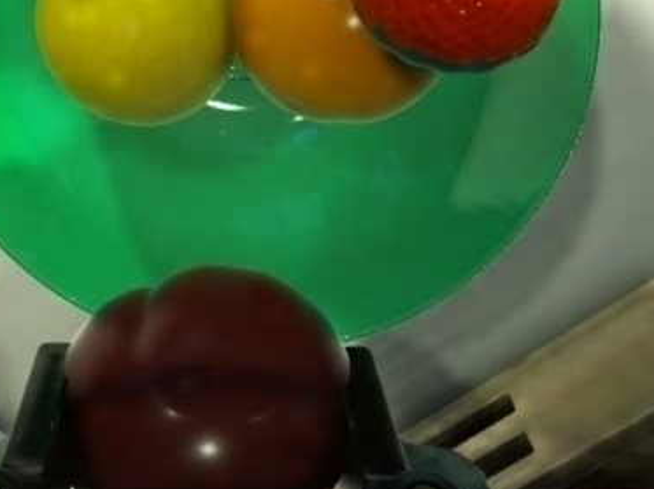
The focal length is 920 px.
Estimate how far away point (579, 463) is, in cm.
27.6
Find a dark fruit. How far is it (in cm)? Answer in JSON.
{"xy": [155, 374], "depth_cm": 14.8}
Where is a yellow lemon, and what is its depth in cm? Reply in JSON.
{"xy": [121, 32], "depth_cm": 22.3}
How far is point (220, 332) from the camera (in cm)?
15.1
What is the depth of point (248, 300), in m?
0.157
